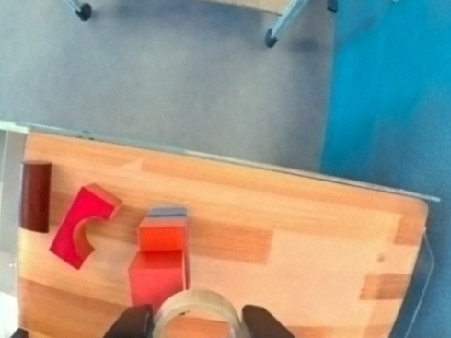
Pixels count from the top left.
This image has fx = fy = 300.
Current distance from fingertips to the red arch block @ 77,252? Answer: 4.7 inches
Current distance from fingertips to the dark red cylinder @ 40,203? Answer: 6.1 inches
